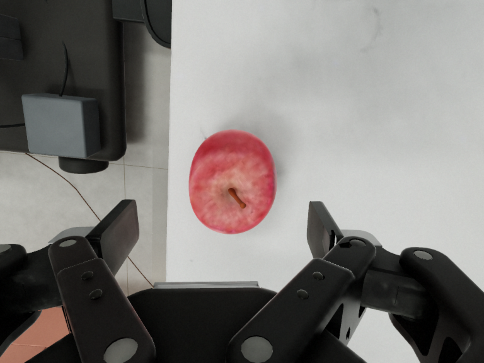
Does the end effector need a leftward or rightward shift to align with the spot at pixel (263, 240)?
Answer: From what I can see, right.
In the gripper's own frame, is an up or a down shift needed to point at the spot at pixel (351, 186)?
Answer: To aim directly at the spot at pixel (351, 186), the end effector must shift, in its own frame, down.
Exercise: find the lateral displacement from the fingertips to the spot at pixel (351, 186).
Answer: Best guess: 109 mm to the right.
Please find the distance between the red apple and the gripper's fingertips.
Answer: Around 41 mm, I'd say.
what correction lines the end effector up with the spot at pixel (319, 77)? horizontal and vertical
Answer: Shift 71 mm to the right and 70 mm up.
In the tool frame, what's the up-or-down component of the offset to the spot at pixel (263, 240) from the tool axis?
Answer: About 80 mm down.
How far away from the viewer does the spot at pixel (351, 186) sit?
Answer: It's roughly 259 mm from the lens.
